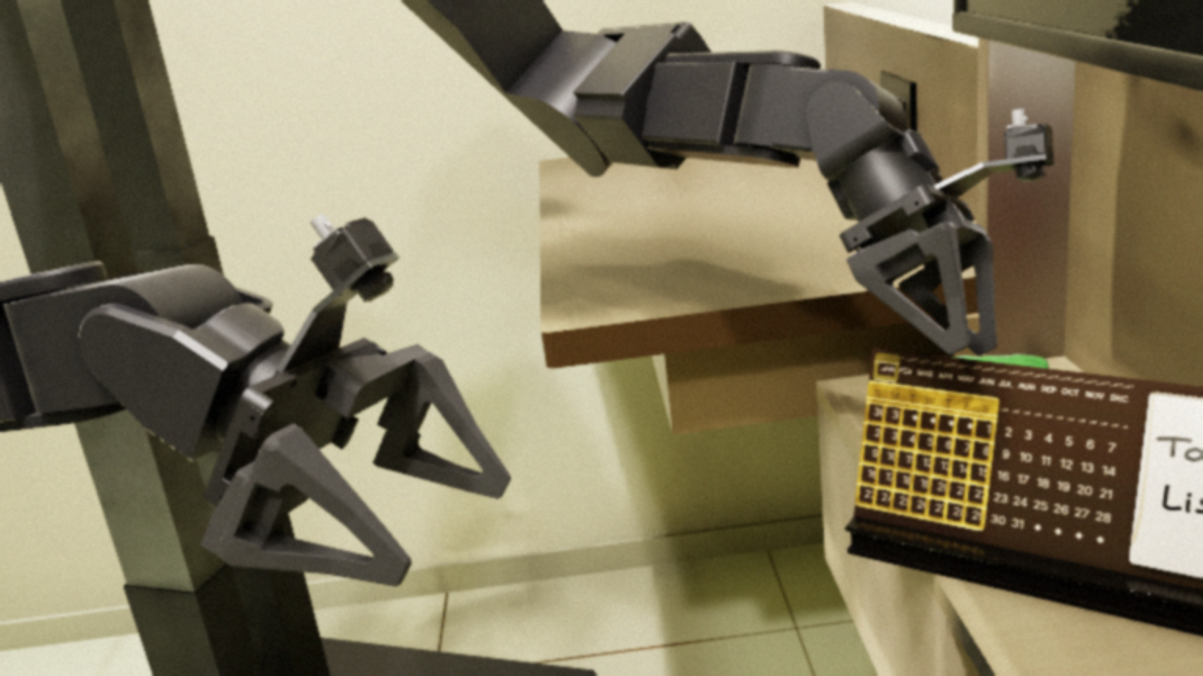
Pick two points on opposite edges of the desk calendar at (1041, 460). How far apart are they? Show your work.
Physical span ≈ 14.3 cm
Edges: (1021, 594), (1056, 369)
Span in the image = √((1056 − 1021)² + (594 − 369)²) = 228 px
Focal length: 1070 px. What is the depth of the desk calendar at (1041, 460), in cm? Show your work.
Depth = focal length × physical span / span in the image = 1070 × 14.3 / 228 = 67.1 cm
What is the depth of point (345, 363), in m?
0.519
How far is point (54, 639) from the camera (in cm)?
196.7
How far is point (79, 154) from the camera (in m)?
0.822
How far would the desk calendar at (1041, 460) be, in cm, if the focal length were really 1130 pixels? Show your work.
Depth = focal length × physical span / span in the image = 1130 × 14.3 / 228 = 70.9 cm
